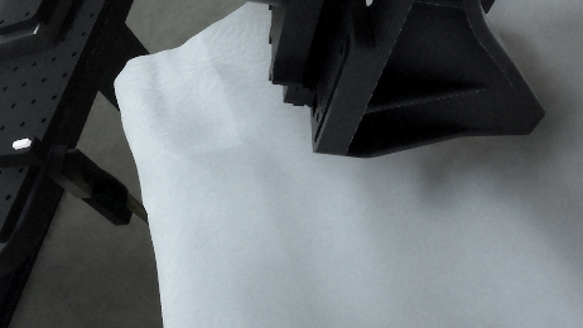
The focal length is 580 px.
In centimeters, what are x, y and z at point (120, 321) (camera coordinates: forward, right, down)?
(137.7, -41.4, 38.1)

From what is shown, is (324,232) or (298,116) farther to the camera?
(298,116)

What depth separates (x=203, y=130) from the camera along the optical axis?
10.34 inches

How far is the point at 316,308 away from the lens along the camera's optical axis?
0.207 metres

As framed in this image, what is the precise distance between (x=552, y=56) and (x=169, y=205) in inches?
6.81

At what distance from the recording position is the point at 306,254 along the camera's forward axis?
0.717 ft

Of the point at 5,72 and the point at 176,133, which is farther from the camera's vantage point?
the point at 5,72

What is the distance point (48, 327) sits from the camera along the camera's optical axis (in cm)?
145.6

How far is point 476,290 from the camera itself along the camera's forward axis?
208 mm

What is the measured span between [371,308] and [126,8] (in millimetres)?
576

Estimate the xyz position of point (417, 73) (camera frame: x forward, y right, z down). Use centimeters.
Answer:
(19.4, 4.1, -2.9)

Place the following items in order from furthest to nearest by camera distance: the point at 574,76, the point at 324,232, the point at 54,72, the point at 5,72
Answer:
the point at 5,72 → the point at 54,72 → the point at 574,76 → the point at 324,232

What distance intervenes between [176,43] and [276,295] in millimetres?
1825

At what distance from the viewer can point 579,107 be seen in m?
0.237

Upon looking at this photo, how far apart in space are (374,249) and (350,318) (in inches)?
1.09

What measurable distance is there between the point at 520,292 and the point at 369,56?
0.321 feet

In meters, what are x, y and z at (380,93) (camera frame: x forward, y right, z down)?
(0.188, 0.028, -0.022)

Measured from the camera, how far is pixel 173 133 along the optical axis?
0.858ft

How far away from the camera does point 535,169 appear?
22.5cm

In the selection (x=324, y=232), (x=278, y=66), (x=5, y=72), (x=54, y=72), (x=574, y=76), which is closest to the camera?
(x=278, y=66)

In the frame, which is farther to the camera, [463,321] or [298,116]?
[298,116]

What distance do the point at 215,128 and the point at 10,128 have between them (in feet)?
1.330

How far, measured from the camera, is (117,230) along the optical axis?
1.553 metres
